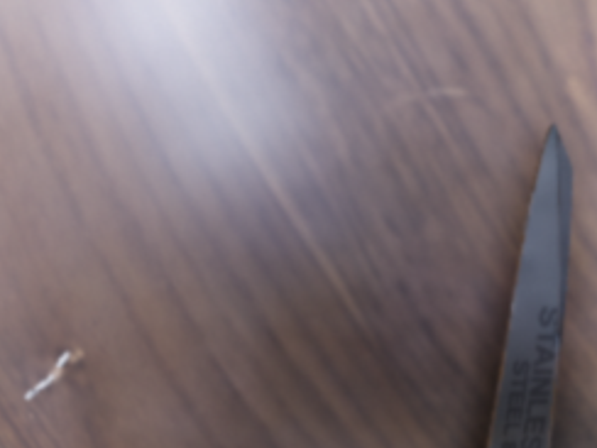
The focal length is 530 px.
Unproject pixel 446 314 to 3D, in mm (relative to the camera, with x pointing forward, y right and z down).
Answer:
(110, 31, 20)

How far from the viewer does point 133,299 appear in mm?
114

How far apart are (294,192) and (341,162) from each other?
0.011 meters

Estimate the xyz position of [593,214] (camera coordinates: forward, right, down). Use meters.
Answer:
(0.106, 0.066, -0.002)

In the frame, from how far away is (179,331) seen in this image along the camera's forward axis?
0.373 ft

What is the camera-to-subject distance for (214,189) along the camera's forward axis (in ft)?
0.364

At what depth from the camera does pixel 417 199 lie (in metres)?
0.108

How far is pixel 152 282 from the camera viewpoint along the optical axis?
0.113 m

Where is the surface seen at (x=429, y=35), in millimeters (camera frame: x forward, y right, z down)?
(105, 27, -40)

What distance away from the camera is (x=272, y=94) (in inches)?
4.28

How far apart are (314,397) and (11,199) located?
3.30 inches

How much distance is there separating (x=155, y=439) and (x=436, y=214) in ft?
0.273

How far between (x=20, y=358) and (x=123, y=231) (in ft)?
0.145

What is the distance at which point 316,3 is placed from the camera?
10.7cm

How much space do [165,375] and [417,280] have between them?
60 mm

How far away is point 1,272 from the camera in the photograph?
11.6 centimetres

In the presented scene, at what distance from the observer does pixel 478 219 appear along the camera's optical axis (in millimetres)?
108

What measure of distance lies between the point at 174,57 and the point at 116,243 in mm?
42
